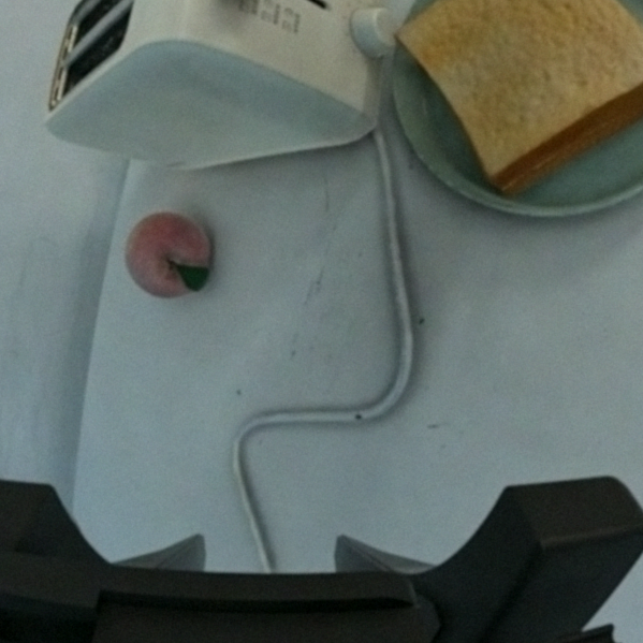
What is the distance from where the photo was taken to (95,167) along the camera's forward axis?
0.533 m

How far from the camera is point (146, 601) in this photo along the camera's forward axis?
35 millimetres

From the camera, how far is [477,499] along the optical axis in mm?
244

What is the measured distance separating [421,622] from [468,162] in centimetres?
25.9

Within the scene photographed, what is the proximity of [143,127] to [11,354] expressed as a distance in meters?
0.432

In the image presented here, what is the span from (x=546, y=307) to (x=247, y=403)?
0.798 ft

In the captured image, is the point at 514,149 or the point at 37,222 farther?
the point at 37,222

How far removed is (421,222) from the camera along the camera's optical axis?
0.279 meters

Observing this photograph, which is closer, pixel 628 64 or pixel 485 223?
pixel 628 64

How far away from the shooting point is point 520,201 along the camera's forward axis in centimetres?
23.4

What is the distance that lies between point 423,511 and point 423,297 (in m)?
0.126

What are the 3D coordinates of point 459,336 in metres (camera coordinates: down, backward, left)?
(0.007, -0.260, -0.077)

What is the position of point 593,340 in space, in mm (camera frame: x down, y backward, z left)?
(6, -210, -134)

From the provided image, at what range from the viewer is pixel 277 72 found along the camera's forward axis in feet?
0.697

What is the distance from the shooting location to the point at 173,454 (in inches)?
17.89

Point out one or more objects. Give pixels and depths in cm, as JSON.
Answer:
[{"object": "white toaster", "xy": [277, 10], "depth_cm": 20.5}, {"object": "white power cord", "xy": [398, 292], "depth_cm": 27.2}, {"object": "pink peach", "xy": [180, 253], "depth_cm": 38.2}]

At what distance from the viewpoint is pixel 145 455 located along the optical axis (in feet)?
1.627

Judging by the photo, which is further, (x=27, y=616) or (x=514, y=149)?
(x=514, y=149)
